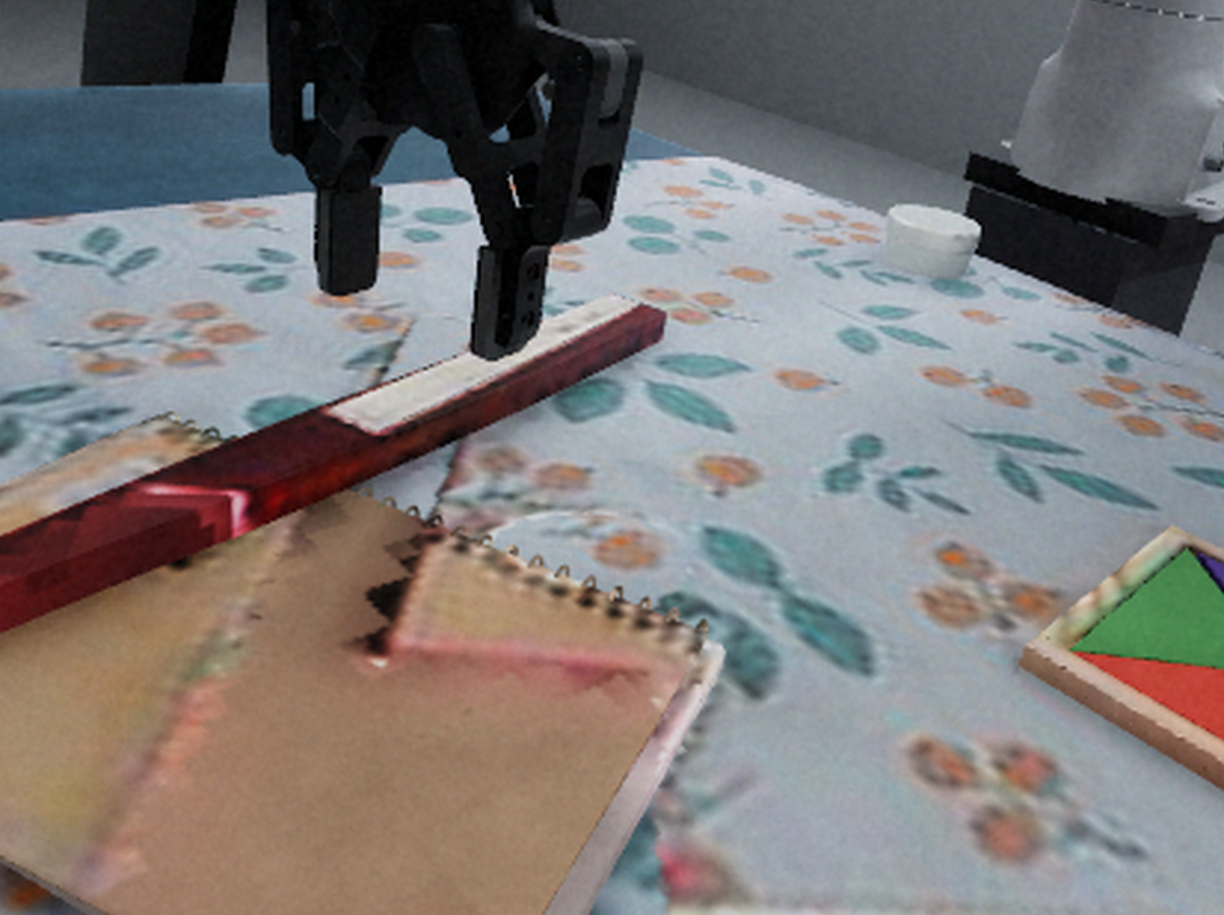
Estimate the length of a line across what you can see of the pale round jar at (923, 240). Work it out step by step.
Real span ≈ 5.2 cm
Opposite edges: (886, 233), (974, 251)
Apparent span = √((974 − 886)² + (251 − 233)²) = 90 px
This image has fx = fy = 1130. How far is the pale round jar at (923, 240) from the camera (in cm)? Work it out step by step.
Distance from the camera = focal length × real span / apparent span = 1130 × 5.2 / 90 = 65.3 cm
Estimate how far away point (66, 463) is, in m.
0.355
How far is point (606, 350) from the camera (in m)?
0.486
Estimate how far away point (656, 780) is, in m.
0.273
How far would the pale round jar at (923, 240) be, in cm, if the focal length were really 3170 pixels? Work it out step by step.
Distance from the camera = focal length × real span / apparent span = 3170 × 5.2 / 90 = 183.2 cm
